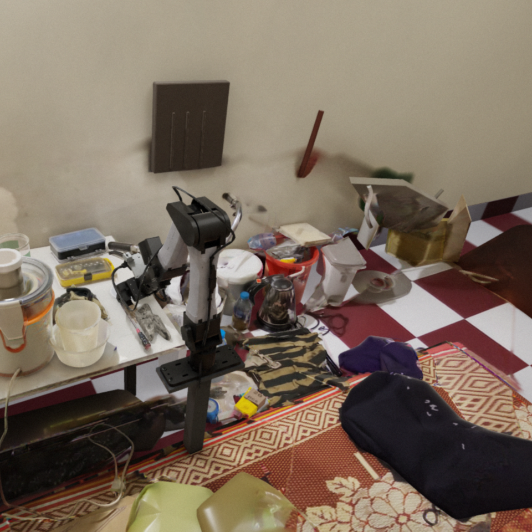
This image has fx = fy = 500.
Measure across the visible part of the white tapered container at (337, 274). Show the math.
True size: about 30.6 cm
Edge pixels: (328, 304), (349, 238)
Size in the image = sqrt((349 - 328)^2 + (304 - 238)^2) = 69 px
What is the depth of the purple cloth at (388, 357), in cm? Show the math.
True size: about 27.1 cm
Edge pixels: (339, 354), (418, 359)
Size in the image = sqrt((418 - 339)^2 + (359 - 354)^2) = 79 px
Distance from the camera = focal length * true size / size in the image = 500 * 27.1 / 79 = 171.5 cm
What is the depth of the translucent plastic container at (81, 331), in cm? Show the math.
True size: about 9.4 cm
Edge pixels: (57, 325), (98, 325)
Size in the image = 98 - 57 = 41 px
Distance from the camera = focal length * true size / size in the image = 500 * 9.4 / 41 = 114.6 cm
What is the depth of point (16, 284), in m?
1.10
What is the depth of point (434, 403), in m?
1.57
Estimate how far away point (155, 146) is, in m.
1.62
